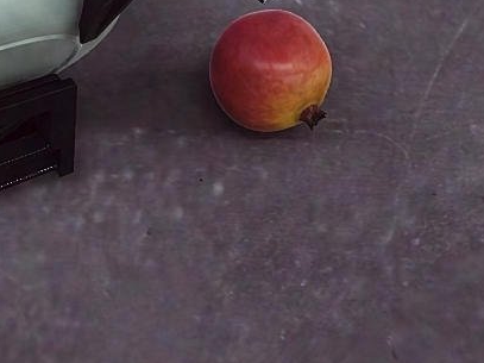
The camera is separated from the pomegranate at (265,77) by 52.8 centimeters.
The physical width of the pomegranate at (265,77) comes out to 7.8 centimeters.
